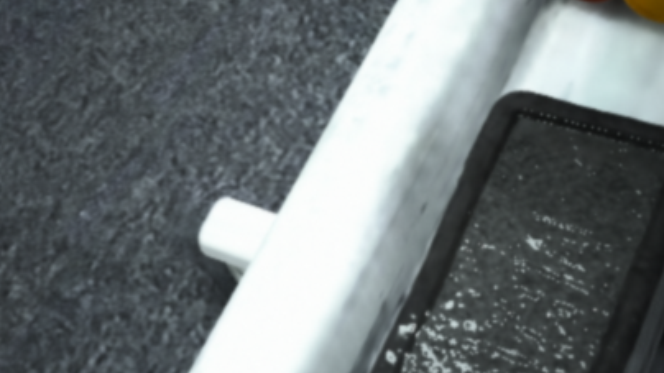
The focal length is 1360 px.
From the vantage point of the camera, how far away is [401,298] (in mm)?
321

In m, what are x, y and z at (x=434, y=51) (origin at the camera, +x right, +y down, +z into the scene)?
(0.025, -0.033, 0.333)

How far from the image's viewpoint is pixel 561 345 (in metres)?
0.276

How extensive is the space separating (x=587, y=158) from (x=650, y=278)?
0.108 feet

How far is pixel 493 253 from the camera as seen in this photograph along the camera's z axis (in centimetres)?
28.9

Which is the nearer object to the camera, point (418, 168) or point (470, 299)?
point (470, 299)

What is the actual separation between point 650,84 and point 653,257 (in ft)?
0.251

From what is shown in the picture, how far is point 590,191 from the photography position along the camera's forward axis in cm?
29.7

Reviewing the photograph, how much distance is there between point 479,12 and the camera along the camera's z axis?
0.343 meters

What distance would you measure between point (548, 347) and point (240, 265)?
881mm

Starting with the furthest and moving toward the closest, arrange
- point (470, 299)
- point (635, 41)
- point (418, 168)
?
point (635, 41) > point (418, 168) > point (470, 299)

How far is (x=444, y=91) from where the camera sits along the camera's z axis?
332mm

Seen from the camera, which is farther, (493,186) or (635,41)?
(635,41)

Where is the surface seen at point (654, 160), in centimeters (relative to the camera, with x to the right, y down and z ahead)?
(7.0, -0.6, 29.9)

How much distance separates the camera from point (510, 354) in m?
0.276

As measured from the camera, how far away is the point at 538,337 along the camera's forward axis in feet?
0.911

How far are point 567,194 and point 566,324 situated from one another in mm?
32
